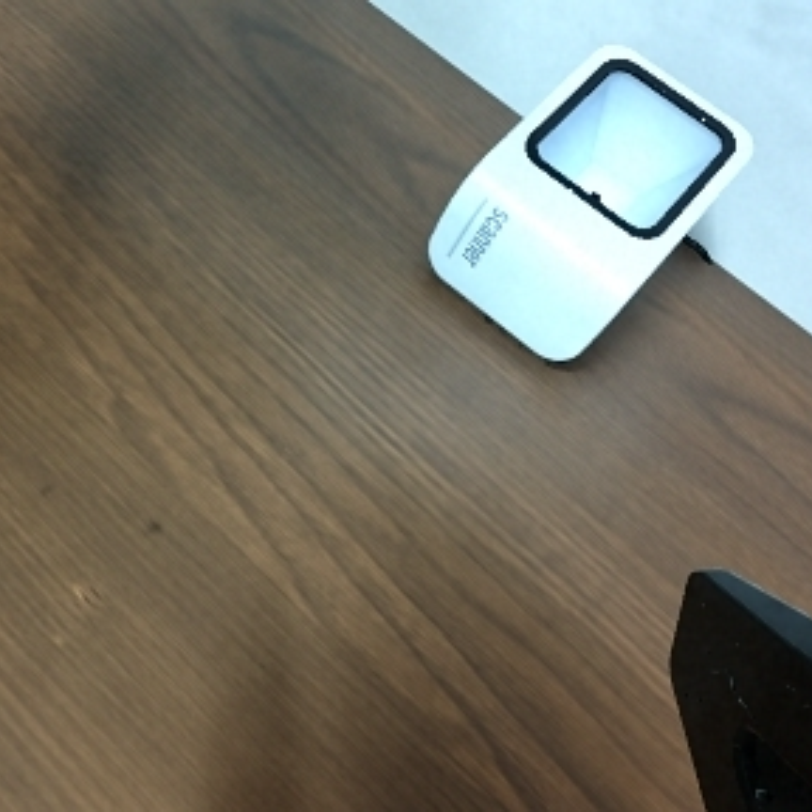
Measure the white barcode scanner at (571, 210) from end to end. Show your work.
Physical size ≈ 14.4 cm
Opposite edges: (484, 312), (681, 84)
Size in the image = √((681 - 484)² + (312 - 84)²) = 301 px
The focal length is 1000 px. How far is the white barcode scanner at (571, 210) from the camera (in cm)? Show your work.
Distance from the camera = focal length · physical size / size in the image = 1000 · 14.4 / 301 = 47.8 cm
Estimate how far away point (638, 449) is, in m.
0.45
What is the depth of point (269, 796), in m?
0.30
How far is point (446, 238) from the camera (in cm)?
45.9
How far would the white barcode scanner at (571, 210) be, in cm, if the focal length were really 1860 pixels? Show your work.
Distance from the camera = focal length · physical size / size in the image = 1860 · 14.4 / 301 = 89.0 cm
